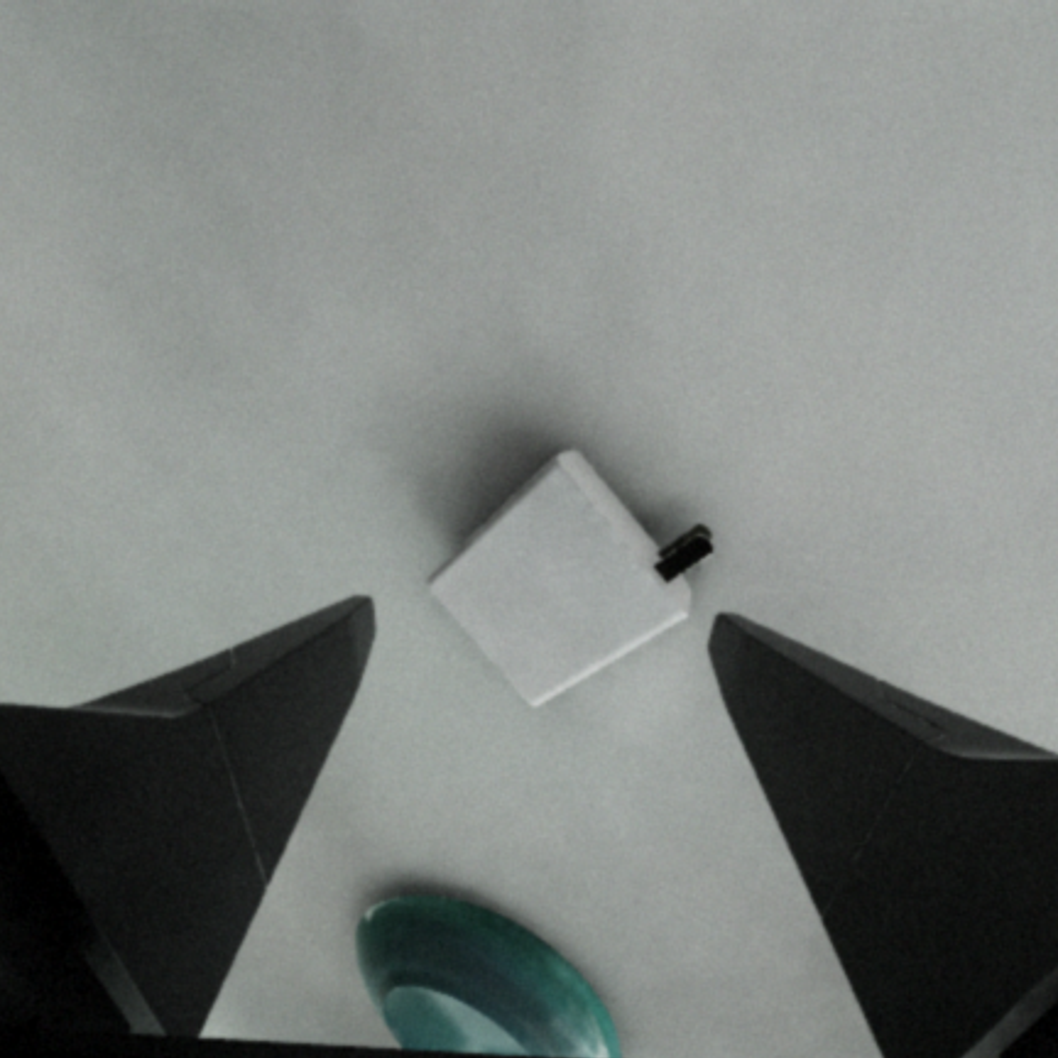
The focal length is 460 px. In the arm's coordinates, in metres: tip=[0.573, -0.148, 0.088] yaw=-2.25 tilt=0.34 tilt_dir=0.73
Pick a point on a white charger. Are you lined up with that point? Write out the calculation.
White charger: pixel (589, 608)
Going straight down, the gripper lands at: (573, 581)
Offset right in the picture ≈ 0.006 m
Offset up in the picture ≈ -0.008 m
Picture right, in the arm's axes = (cos(yaw), sin(yaw)) = (cos(-2.25), sin(-2.25)) = (-0.628, -0.778)
Picture up, in the arm's axes = (-sin(yaw), cos(yaw)) = (0.778, -0.628)
Move = offset right · picture right + offset up · picture up = 0.006 · (-0.628, -0.778) + (-0.008) · (0.778, -0.628) = (-0.010, 0.000) m
Target = tip + move = (0.573, -0.148) + (-0.010, 0.000) = (0.563, -0.148) m
Length of the move = √((-0.010)² + 0.000²) = 0.010 m
Lined up (within 0.02 m)? 0.010 < 0.02, so yes
